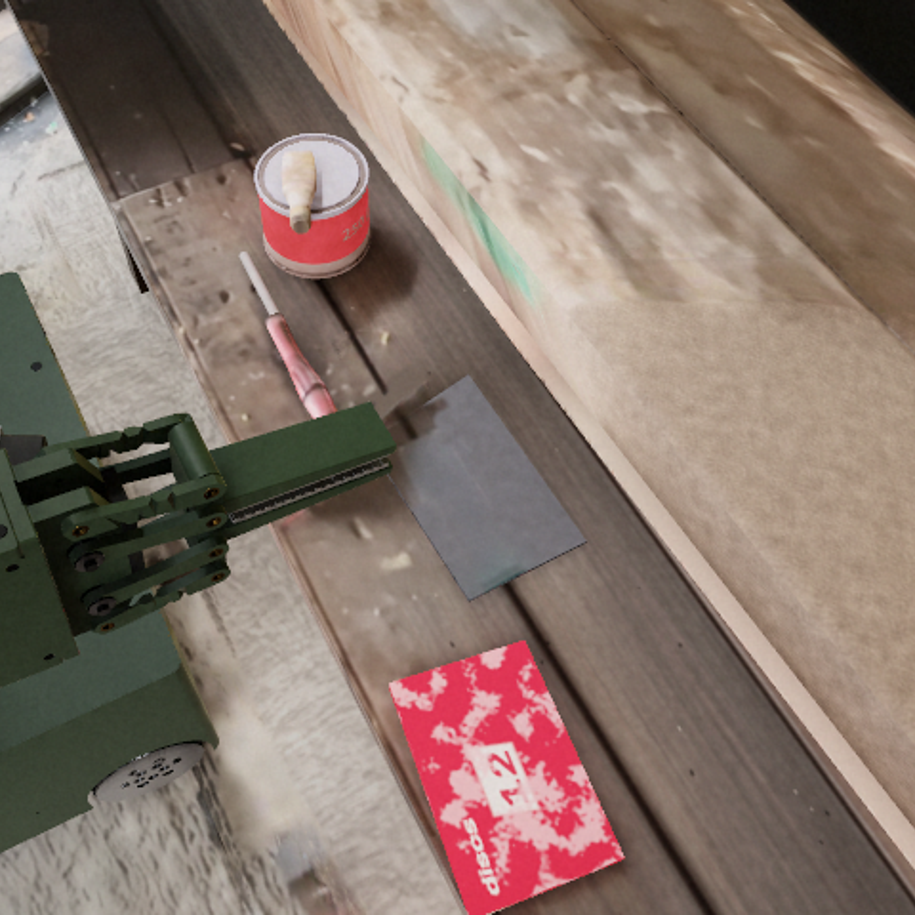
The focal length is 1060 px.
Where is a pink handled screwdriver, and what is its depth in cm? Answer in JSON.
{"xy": [311, 399], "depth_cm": 67.5}
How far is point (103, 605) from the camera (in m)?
0.392
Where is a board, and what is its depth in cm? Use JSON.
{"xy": [8, 65], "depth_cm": 185.8}
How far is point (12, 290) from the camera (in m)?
1.219
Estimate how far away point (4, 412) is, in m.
1.133
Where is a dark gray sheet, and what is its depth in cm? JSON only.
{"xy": [439, 447], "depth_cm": 67.2}
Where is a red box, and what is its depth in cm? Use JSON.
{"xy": [525, 780], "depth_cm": 56.1}
